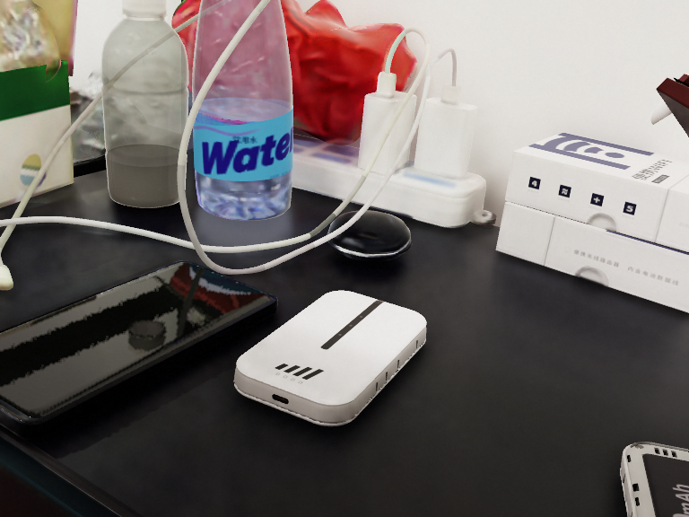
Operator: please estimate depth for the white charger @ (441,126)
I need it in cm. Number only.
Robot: 59.8
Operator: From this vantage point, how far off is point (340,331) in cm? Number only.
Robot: 39.8
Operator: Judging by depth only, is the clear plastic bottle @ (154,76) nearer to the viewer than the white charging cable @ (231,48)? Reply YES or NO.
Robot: NO
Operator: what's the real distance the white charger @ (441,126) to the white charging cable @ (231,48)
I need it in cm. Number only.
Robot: 20.3
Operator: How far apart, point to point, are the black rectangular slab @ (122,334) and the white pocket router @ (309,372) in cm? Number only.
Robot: 10.0
